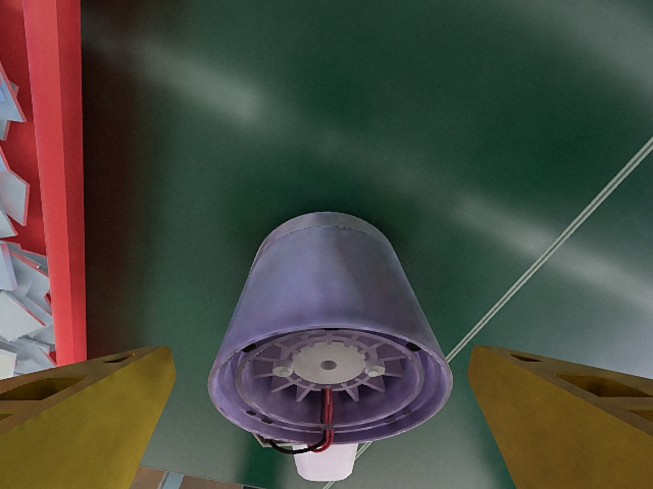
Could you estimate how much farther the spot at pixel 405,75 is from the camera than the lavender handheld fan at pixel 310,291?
I'd say 28 millimetres.
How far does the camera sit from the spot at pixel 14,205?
Its depth is about 87 millimetres.
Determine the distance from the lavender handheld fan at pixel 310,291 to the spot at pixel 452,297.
About 99 millimetres.
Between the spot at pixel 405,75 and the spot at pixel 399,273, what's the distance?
About 68 millimetres.
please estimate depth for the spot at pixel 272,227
103 millimetres from the camera.
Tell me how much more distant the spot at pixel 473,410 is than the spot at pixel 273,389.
Something like 86 millimetres.
